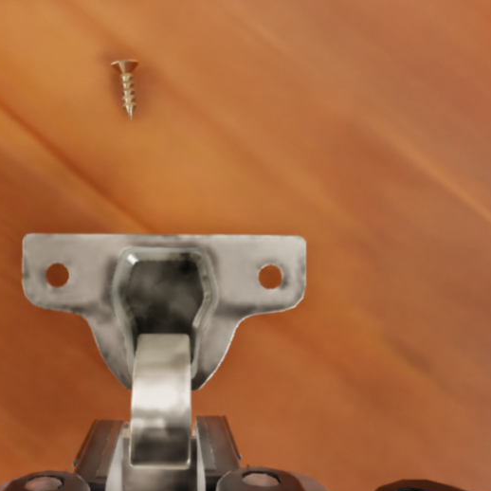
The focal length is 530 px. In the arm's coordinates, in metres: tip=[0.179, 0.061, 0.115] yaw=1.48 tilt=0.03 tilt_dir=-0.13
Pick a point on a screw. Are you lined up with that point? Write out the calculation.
Screw: at (123, 68)
Going straight down, the gripper lands at: (163, 411)
Gap right in the image ≈ -0.012 m
Gap up in the image ≈ 0.098 m
Image right, in the arm's axes = (cos(yaw), sin(yaw)) = (cos(1.48), sin(1.48)) = (0.091, 0.996)
Image up, in the arm's axes = (-sin(yaw), cos(yaw)) = (-0.996, 0.091)
Move = gap right × image right + gap up × image up = -0.012 × (0.091, 0.996) + 0.098 × (-0.996, 0.091) = (-0.099, -0.003) m
Goal = tip + move = (0.179, 0.061) + (-0.099, -0.003) = (0.080, 0.058) m
Length of the move = √((-0.099)² + (-0.003)²) = 0.099 m
Lined up (within 0.02 m)? 0.099 ≥ 0.02, so no
